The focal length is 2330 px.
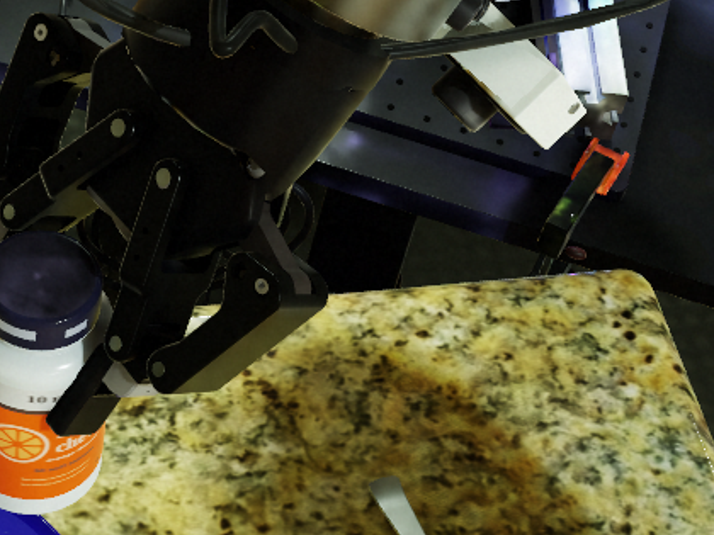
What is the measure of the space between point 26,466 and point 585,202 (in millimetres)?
774

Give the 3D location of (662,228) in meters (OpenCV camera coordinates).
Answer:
(0.201, -0.026, 1.559)

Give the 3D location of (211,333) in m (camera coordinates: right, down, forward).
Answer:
(-0.045, 0.020, 0.720)

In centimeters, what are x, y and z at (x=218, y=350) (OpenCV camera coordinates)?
(-4.3, 2.6, 71.8)

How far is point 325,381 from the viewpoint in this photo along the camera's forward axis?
1146 mm

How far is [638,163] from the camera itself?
159.2 centimetres

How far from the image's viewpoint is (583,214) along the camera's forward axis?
1.55 metres

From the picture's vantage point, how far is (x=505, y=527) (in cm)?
111.2

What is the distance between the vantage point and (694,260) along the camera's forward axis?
1.55 m

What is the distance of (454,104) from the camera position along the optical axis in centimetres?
76.4

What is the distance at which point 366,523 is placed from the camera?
109.8cm

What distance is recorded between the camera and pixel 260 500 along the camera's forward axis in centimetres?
109.6

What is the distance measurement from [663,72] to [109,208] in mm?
959

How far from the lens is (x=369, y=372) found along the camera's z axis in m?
1.15
